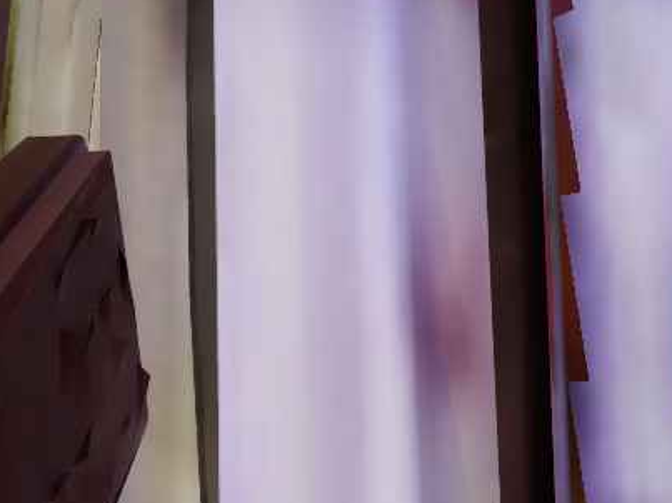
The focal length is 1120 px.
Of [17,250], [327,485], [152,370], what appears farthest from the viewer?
[152,370]

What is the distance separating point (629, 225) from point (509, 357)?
34 millimetres

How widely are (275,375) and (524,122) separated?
0.173 feet

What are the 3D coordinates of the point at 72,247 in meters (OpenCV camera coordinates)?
(-0.015, 0.000, 0.066)

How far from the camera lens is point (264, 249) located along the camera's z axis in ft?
0.363

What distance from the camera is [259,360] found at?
0.361 feet

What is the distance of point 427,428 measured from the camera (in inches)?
4.26

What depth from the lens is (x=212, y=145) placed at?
13.9 centimetres

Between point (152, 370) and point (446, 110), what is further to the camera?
point (152, 370)

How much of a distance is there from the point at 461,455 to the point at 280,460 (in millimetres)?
17

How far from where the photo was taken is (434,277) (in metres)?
0.110

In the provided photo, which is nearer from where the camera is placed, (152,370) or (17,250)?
(17,250)

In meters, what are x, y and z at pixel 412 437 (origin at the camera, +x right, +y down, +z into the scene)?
(0.007, 0.018, 0.107)

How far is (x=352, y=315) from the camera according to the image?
107 mm

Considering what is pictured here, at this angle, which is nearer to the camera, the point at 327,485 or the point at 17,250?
the point at 17,250

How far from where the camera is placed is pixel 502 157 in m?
0.142

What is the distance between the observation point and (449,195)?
0.112m

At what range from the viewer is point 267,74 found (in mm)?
112

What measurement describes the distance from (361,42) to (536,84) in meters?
0.040

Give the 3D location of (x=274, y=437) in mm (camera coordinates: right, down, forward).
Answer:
(-6, 18, 109)

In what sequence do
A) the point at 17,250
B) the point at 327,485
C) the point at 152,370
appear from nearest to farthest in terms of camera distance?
the point at 17,250 → the point at 327,485 → the point at 152,370

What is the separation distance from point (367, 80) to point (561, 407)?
0.040 m
